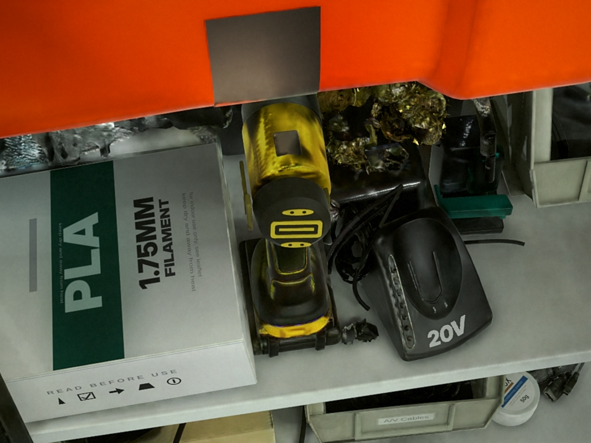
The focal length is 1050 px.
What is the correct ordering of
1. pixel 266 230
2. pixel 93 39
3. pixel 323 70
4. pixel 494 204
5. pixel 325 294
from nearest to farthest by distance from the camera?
pixel 93 39 < pixel 323 70 < pixel 266 230 < pixel 325 294 < pixel 494 204

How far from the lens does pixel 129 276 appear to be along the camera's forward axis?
0.83 m

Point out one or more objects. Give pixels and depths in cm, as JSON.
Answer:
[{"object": "grey bin", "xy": [329, 423], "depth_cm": 110.2}, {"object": "yellow black drill", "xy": [279, 141], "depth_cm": 71.2}, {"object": "white box", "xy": [170, 317], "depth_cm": 80.0}, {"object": "black charger", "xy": [405, 258], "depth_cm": 86.3}]

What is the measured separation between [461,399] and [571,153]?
33.6 centimetres

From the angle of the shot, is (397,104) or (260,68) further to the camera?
(397,104)

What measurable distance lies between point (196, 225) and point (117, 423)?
16.9 cm

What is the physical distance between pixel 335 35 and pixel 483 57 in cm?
5.8

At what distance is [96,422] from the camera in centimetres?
83.7

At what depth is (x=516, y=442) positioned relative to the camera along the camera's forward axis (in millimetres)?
1163

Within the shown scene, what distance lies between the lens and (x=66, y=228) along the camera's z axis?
0.86m

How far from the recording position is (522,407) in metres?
1.16

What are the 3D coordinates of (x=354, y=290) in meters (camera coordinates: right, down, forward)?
(0.049, 0.058, 0.872)

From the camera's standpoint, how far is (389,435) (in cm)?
112.7

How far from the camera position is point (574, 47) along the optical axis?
409 millimetres

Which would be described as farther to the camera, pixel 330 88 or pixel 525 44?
pixel 330 88

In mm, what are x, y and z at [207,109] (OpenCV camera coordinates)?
(-76, -96, 907)

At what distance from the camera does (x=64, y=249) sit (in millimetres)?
847

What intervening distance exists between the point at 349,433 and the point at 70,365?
0.42 m
